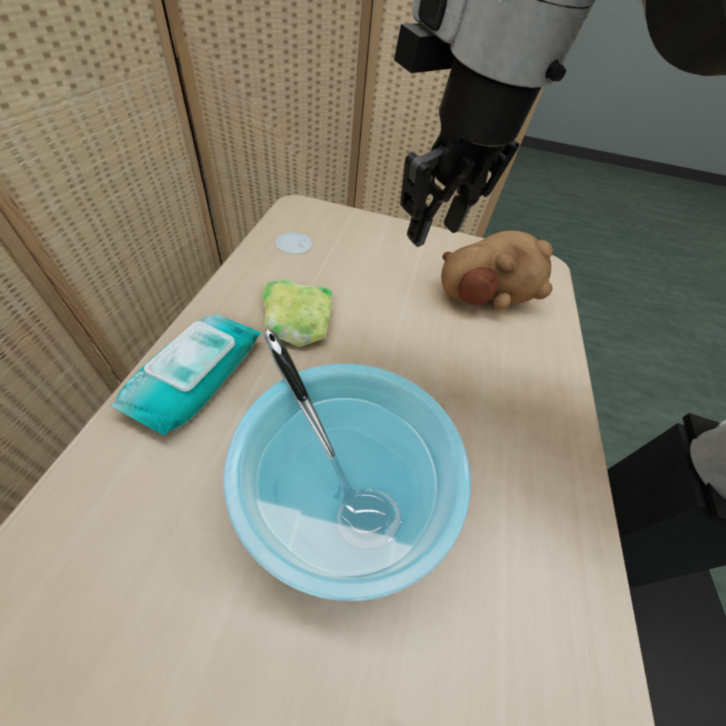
Q: How far do you reckon the spot at pixel (213, 349) is from the blue basin at (380, 539)?
1. 52.0 cm
2. 83.2 cm
3. 32.5 cm
A: 3.
Q: What distance separates the brown plush toy at (525, 266) from the camera?
1. 64.0 cm
2. 91.3 cm
3. 44.9 cm
4. 31.5 cm
A: 1.
Q: Camera distance of the round lid at (296, 243)?
1. 78.1 cm
2. 213.3 cm
3. 129.1 cm
4. 47.2 cm
A: 1.
Q: depth of the spot at pixel (664, 598) relative to the teal wet wipes pack at (173, 378), how much more
1. 21.9 cm
2. 46.9 cm
A: 2.
